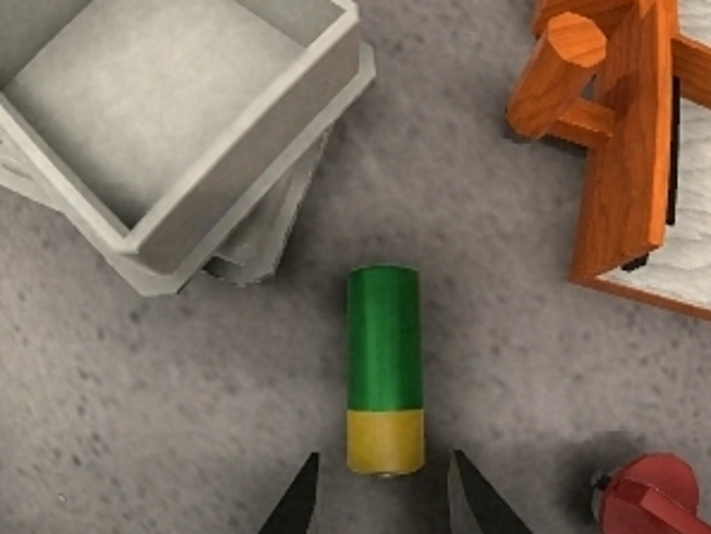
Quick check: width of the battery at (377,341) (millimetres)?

16 millimetres

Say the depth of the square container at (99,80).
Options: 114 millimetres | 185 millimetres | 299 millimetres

114 millimetres

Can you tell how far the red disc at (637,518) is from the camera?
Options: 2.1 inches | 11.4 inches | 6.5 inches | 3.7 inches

3.7 inches

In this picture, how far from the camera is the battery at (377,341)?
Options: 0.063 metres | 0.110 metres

0.110 metres

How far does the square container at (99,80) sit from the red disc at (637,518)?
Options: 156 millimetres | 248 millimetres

156 millimetres

